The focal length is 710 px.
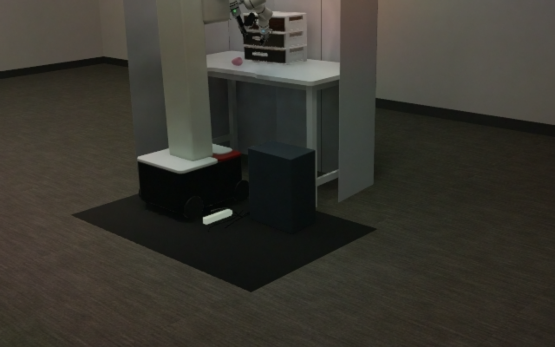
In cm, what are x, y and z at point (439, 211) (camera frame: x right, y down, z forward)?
(90.8, 21.2, 399.5)

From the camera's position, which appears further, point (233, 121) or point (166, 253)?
point (233, 121)

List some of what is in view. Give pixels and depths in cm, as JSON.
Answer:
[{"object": "computer tower", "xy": [286, 210], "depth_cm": 369.3}, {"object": "power strip", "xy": [209, 219], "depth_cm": 387.2}]

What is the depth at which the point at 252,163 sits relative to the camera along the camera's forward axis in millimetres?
3803

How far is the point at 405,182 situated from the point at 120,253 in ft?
6.178

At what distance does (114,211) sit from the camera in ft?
13.422

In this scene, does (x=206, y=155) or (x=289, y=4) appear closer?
(x=206, y=155)

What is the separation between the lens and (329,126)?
15.055 ft

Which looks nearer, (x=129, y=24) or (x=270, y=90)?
(x=129, y=24)

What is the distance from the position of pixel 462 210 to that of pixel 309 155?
973 mm

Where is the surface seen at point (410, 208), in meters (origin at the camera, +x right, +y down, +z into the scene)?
(0.756, 0.199, 4.042)

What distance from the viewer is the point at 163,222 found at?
12.826 ft

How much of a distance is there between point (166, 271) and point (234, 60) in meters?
1.543

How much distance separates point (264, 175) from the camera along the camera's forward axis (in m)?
3.754

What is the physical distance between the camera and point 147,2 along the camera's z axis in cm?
448.7

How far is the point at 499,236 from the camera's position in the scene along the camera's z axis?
3.639m

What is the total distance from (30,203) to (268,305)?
194.5 cm

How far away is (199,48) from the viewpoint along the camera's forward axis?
383.1 cm
